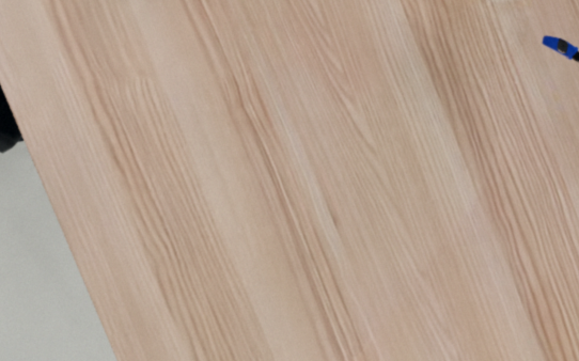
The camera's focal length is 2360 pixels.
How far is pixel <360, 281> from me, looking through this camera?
7.4 ft
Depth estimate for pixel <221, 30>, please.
7.3 ft
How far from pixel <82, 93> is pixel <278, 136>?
0.6 ft
